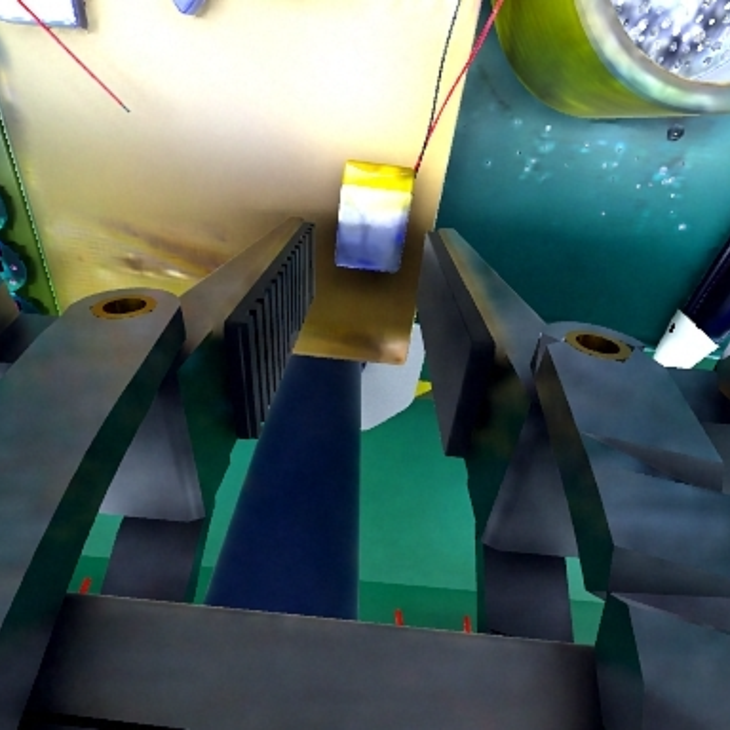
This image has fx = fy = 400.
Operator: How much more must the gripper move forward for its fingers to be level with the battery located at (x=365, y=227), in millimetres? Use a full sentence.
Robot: The along-axis distance from the fingertips to the battery located at (x=365, y=227) works out to 12 millimetres.
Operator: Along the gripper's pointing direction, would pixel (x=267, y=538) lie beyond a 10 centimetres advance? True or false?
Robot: true
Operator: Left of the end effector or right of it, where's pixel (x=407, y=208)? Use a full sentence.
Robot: Compared with the jaws, pixel (x=407, y=208) is off to the right.
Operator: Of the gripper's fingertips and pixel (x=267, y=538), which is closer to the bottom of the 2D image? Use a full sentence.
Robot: Pixel (x=267, y=538) is nearer the bottom of the 2D image than the gripper's fingertips.
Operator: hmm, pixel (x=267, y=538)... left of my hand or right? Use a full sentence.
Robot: Relative to the end effector, pixel (x=267, y=538) falls on the left.
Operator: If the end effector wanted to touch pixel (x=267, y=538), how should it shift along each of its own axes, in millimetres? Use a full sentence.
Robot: Move 109 millimetres to the left, 362 millimetres down and 162 millimetres forward.
